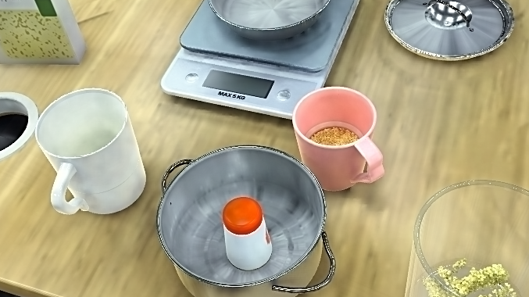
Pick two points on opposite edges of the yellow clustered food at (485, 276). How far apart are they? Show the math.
Real size ≈ 2.0 cm
Opposite edges: (475, 279), (505, 272)
Size in pixels = sqrt((505 - 475)^2 + (279 - 272)^2) = 31 px
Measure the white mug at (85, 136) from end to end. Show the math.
Real size ≈ 10.4 cm
Opposite edges: (75, 90), (104, 213)
Size in pixels = sqrt((104 - 75)^2 + (213 - 90)^2) = 126 px
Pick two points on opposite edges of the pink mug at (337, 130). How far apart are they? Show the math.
Real size ≈ 8.2 cm
Opposite edges: (326, 86), (351, 185)
Size in pixels = sqrt((351 - 326)^2 + (185 - 86)^2) = 102 px
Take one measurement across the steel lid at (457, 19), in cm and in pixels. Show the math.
Real size ≈ 11.9 cm
Opposite edges: (385, 19), (514, 19)
Size in pixels = 514 - 385 = 129 px
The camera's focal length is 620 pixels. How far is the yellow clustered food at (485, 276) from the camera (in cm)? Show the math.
Distance from the camera = focal length * real size / size in pixels = 620 * 2.0 / 31 = 40.0 cm
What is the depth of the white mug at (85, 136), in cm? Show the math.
Distance from the camera = focal length * real size / size in pixels = 620 * 10.4 / 126 = 51.2 cm
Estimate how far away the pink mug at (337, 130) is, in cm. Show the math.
Distance from the camera = focal length * real size / size in pixels = 620 * 8.2 / 102 = 49.8 cm
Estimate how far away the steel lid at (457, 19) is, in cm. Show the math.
Distance from the camera = focal length * real size / size in pixels = 620 * 11.9 / 129 = 57.2 cm
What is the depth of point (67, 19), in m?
0.616
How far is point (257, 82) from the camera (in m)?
0.574
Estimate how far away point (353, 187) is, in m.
0.510
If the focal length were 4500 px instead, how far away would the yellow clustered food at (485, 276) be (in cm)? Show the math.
Distance from the camera = focal length * real size / size in pixels = 4500 * 2.0 / 31 = 290.3 cm
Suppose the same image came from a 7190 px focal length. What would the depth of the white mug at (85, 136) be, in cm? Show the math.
Distance from the camera = focal length * real size / size in pixels = 7190 * 10.4 / 126 = 593.5 cm
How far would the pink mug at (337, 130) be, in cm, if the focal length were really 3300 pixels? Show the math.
Distance from the camera = focal length * real size / size in pixels = 3300 * 8.2 / 102 = 265.3 cm
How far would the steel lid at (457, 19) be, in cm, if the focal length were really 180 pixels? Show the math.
Distance from the camera = focal length * real size / size in pixels = 180 * 11.9 / 129 = 16.6 cm
